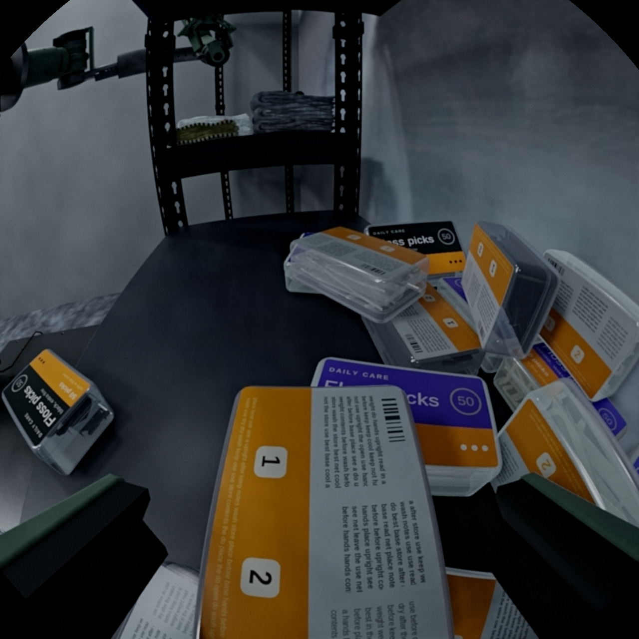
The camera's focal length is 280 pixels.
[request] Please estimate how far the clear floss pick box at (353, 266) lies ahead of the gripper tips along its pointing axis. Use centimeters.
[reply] 10
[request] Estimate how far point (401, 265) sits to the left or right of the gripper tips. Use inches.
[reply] 2 to the right
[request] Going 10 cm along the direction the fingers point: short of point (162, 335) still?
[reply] yes
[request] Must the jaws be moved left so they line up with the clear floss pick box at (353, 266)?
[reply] no
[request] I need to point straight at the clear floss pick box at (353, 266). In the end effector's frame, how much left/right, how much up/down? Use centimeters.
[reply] 2 to the right, 8 up
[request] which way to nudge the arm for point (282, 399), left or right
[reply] left
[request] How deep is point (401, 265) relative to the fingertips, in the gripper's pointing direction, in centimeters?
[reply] 10
